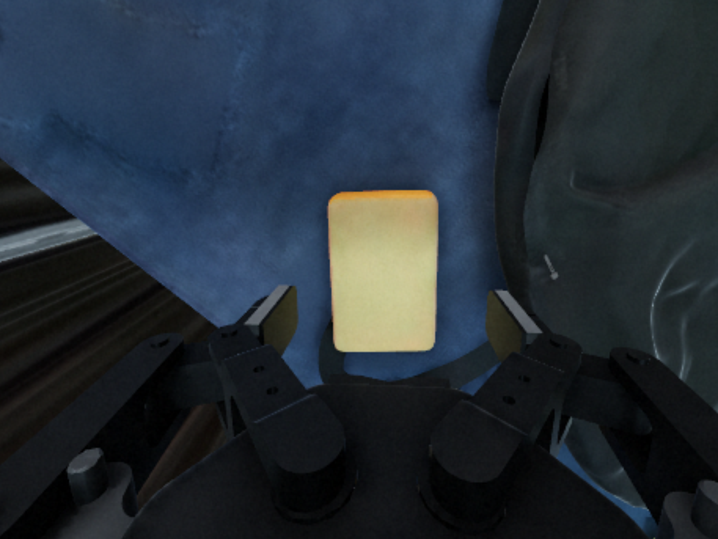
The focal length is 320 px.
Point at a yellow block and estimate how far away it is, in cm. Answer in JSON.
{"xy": [406, 233], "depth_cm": 19.9}
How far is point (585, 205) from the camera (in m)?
0.157
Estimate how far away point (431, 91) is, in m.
0.207
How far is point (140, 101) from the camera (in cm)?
20.9
